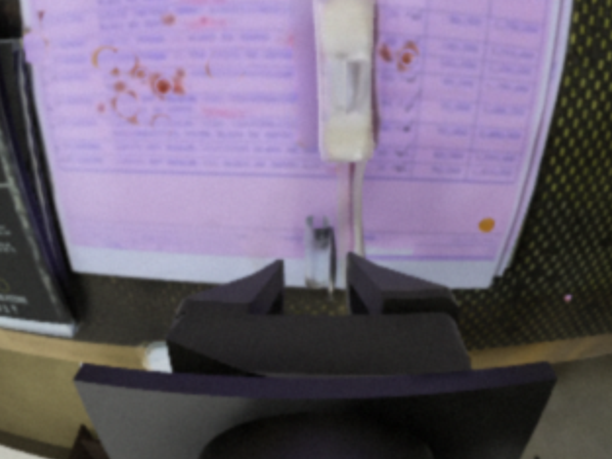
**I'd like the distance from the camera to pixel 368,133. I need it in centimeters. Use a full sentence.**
The z-distance from the camera to pixel 368,133 is 15.9 cm.

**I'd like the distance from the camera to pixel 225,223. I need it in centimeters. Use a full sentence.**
The z-distance from the camera to pixel 225,223 is 19.6 cm.

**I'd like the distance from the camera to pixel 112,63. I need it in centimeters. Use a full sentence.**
The z-distance from the camera to pixel 112,63 is 15.6 cm.

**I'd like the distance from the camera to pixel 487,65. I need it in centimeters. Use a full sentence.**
The z-distance from the camera to pixel 487,65 is 15.3 cm.

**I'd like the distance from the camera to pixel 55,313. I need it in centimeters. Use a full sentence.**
The z-distance from the camera to pixel 55,313 is 21.2 cm.

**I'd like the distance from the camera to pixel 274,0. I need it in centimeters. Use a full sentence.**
The z-distance from the camera to pixel 274,0 is 14.3 cm.

